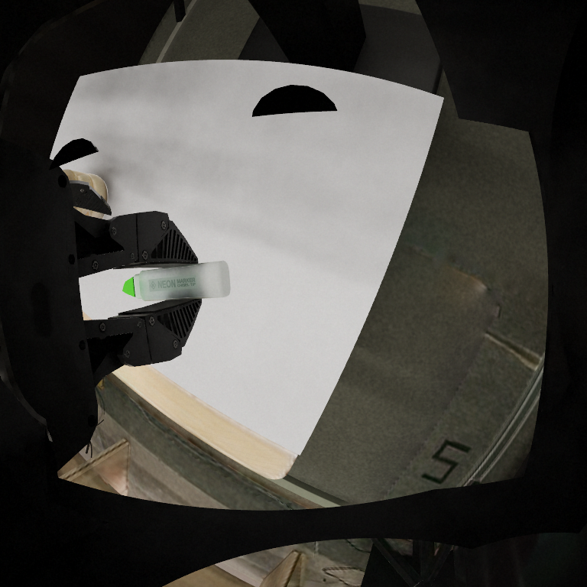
nearer to lens (the point at (435, 64) / the highlighter pen at (158, 287))	highlighter pen at (158, 287)
depth at the point at (133, 259) (millimeters)	122
the point at (110, 180) camera range (millimeters)	439
farther-by the point at (143, 49) vs the point at (122, 165) (millimeters)	708
camera-to-point at (137, 40) distance (millimeters)	1067
